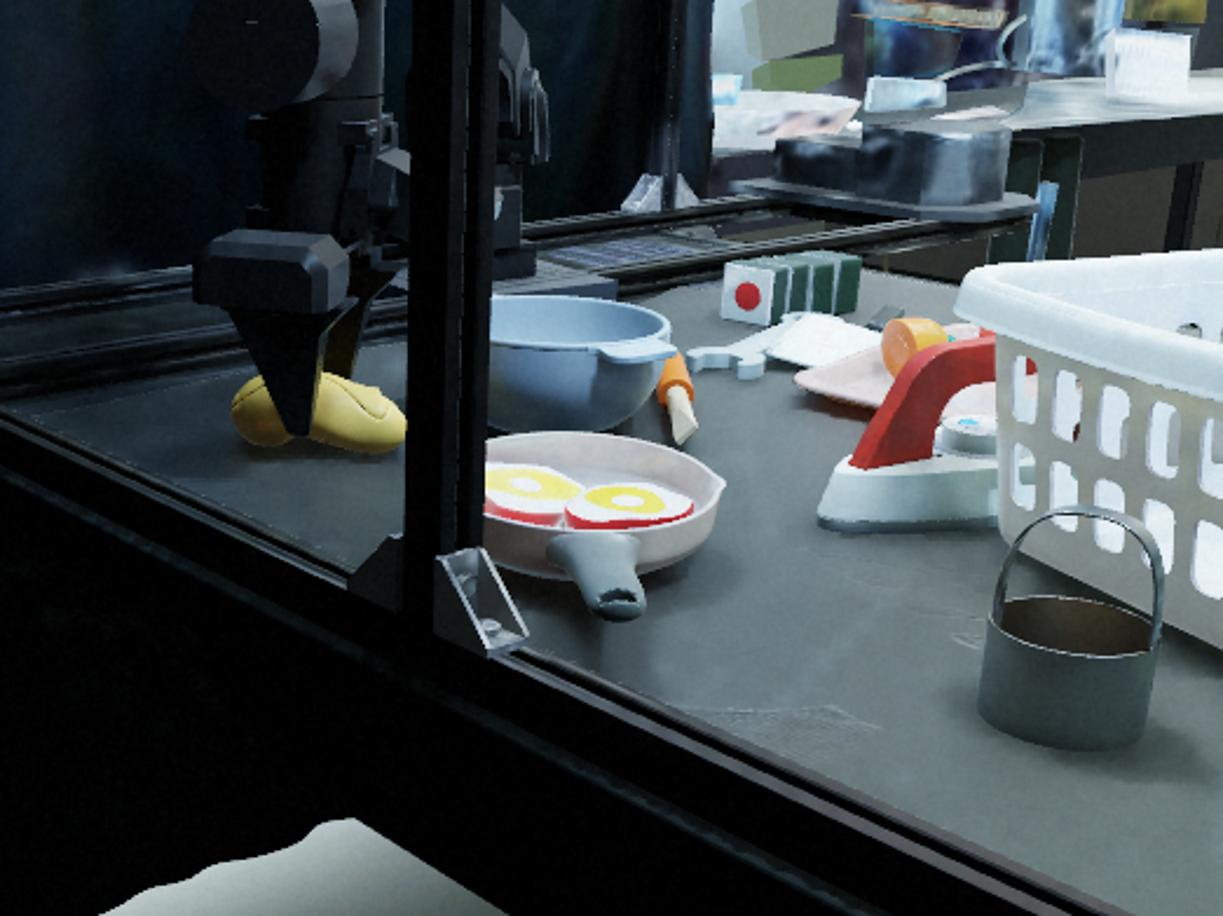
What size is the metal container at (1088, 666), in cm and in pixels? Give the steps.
True size ~ 7.7 cm
Opposite edges: (1052, 747), (1097, 506)
Size in pixels = sqrt((1097 - 1052)**2 + (747 - 506)**2) = 245 px
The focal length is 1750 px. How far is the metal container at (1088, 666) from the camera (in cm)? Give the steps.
Depth = focal length * true size / size in pixels = 1750 * 7.7 / 245 = 55.0 cm
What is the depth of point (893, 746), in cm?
55.5
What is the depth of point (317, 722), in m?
0.703
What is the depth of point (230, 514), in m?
0.711
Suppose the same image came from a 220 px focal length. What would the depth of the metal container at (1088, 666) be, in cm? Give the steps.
Depth = focal length * true size / size in pixels = 220 * 7.7 / 245 = 6.9 cm
